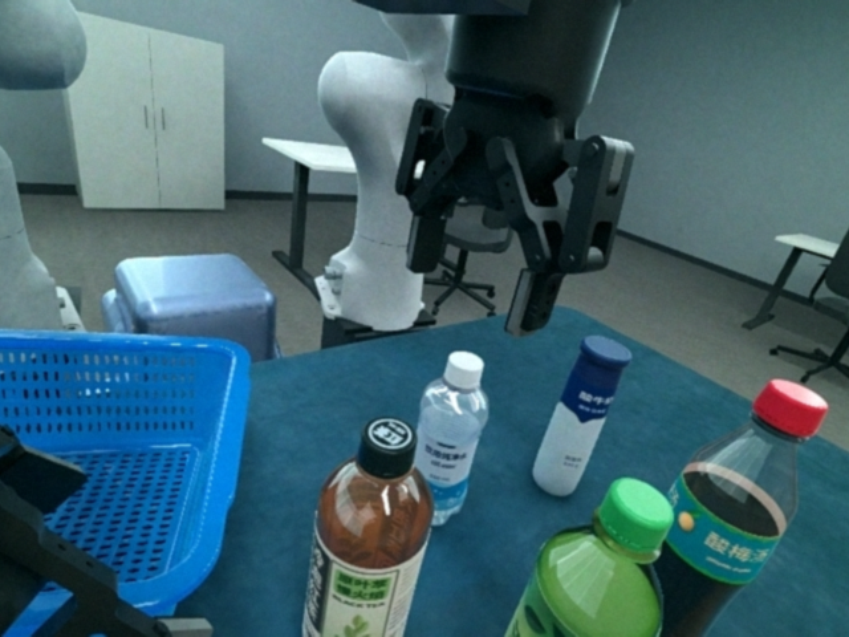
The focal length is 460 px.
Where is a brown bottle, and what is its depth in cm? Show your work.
Position in the image: (376, 547)
Opposite edges: (313, 543), (422, 558)
Span in pixels = √((422 - 313)² + (558 - 543)²) = 110 px
Real span ≈ 6.0 cm
Depth = focal length × real span / span in pixels = 460 × 6.0 / 110 = 25.1 cm
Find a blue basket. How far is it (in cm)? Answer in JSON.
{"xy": [211, 360], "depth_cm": 43.7}
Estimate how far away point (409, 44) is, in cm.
64.8
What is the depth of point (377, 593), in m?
0.24
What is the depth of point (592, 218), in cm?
19.8
